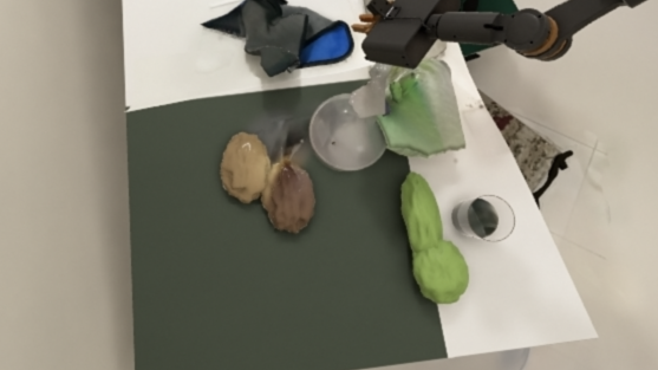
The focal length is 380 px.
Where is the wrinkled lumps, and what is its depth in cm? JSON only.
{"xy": [282, 199], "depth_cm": 76.2}
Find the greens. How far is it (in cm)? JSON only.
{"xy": [441, 273], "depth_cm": 70.8}
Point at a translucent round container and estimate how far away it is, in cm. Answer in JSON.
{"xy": [345, 125], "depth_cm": 77.1}
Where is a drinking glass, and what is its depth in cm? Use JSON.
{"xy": [479, 215], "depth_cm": 75.6}
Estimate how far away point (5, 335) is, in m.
0.523
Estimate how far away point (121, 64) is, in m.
1.424
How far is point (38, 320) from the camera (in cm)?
59.6
